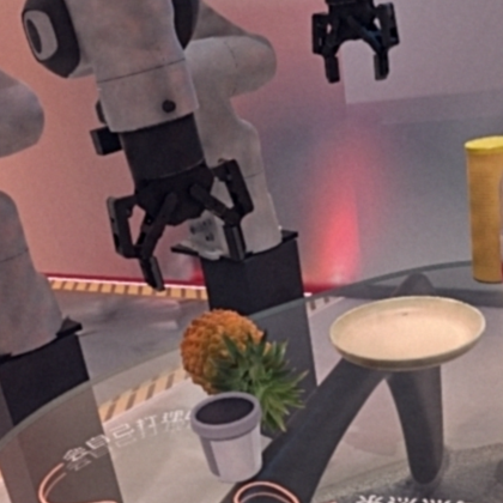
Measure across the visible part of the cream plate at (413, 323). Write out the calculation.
True size ≈ 19.5 cm
Edges: (329, 334), (483, 334)
Size in the image = 483 − 329 = 154 px
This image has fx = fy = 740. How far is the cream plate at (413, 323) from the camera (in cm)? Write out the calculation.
Depth = focal length × true size ÷ size in the image = 740 × 19.5 ÷ 154 = 93.7 cm
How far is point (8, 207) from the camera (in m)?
1.085
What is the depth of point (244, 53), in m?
1.321
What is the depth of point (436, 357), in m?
0.852
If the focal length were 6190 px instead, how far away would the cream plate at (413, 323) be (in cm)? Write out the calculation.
Depth = focal length × true size ÷ size in the image = 6190 × 19.5 ÷ 154 = 783.8 cm
